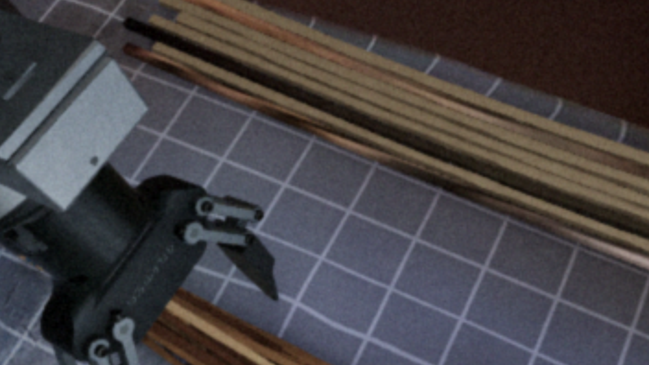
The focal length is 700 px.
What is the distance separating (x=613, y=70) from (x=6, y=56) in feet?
4.677

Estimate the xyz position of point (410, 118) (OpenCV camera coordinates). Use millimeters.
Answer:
(62, -45, 498)

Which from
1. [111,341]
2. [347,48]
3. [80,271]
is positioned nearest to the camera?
[80,271]

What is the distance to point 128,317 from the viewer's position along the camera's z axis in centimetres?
30.1

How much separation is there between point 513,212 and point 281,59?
0.679 ft

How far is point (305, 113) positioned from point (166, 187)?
0.661 feet

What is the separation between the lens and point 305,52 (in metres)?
0.532

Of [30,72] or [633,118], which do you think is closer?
[30,72]

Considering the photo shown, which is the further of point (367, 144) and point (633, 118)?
point (633, 118)

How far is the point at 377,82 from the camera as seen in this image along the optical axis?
20.23 inches

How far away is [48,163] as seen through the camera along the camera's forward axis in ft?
0.580

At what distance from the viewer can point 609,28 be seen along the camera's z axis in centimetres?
147.7

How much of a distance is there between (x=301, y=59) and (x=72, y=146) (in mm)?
362

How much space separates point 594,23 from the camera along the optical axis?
1.487m

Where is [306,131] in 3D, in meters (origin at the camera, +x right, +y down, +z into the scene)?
(-0.012, -0.036, 0.504)

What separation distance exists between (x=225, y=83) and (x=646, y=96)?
113.0cm

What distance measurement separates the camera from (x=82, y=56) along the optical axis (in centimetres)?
17.9

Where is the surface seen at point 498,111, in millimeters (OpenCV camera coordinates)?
(125, -51, 494)

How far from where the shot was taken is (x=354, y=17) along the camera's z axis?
1542mm

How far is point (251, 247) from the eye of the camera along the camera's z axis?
0.368 metres

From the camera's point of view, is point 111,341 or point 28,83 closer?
point 28,83

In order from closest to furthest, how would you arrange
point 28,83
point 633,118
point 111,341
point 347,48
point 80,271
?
point 28,83 → point 80,271 → point 111,341 → point 347,48 → point 633,118

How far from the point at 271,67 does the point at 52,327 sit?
28.2 centimetres
